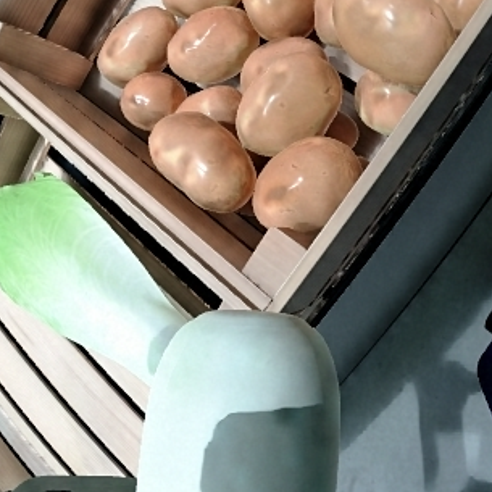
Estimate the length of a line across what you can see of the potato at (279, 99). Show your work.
Physical span ≈ 5.8 cm
Opposite edges: (251, 83), (327, 128)
Apparent span = √((327 - 251)² + (128 - 83)²) = 88 px
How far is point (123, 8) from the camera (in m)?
0.445
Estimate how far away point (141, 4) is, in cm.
44.2
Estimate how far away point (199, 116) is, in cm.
32.1
